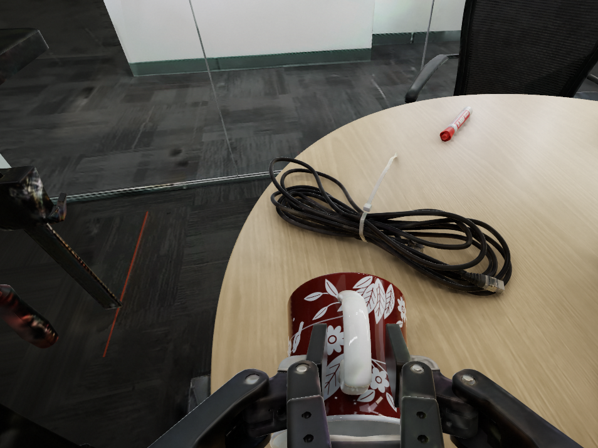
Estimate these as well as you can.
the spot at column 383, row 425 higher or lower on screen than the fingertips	lower
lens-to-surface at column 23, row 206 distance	22 centimetres
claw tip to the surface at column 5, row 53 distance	35 centimetres
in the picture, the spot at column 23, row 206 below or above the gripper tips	above
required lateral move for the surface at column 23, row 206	left
